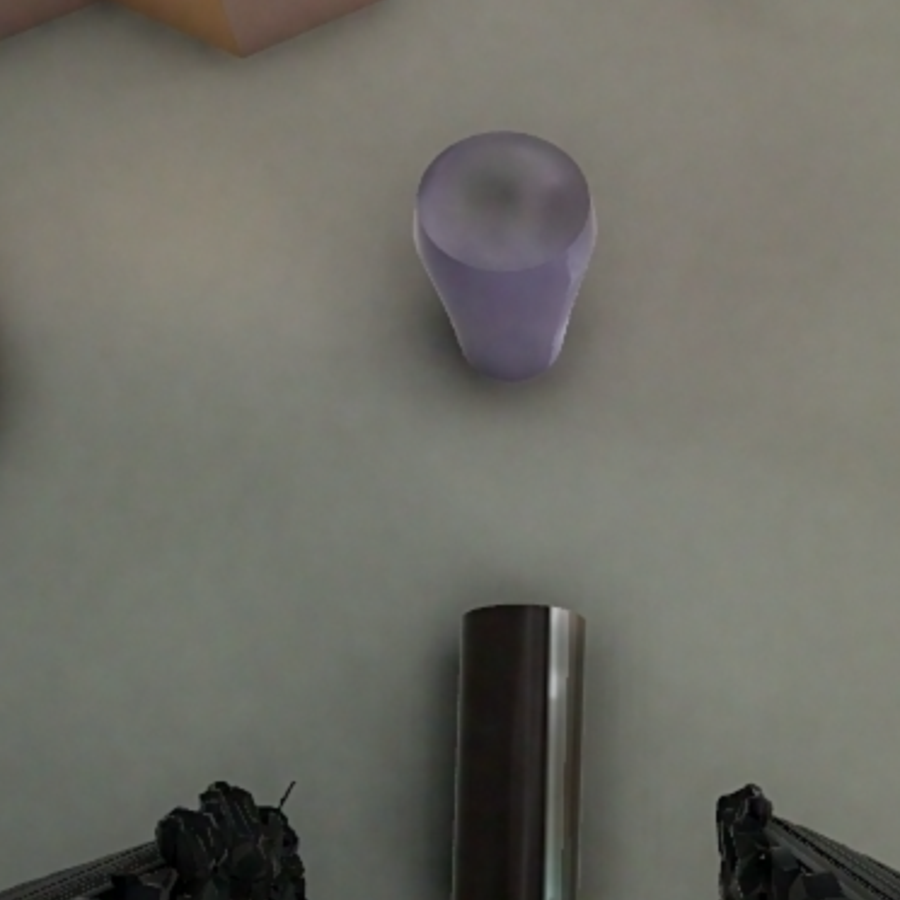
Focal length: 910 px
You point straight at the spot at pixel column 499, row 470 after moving 0.6 cm left and 2.1 cm up.
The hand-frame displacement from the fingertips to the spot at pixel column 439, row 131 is 1.9 cm left, 7.8 cm up and 11.5 cm forward.
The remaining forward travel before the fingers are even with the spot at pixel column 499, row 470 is 7.6 cm.
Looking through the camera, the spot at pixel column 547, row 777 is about 11.3 cm away.
